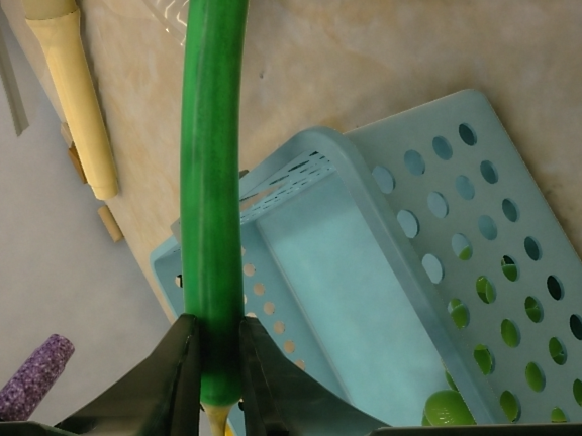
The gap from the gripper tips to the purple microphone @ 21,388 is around 37.8 centimetres.
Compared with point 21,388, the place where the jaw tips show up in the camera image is higher.
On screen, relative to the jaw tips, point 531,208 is higher.
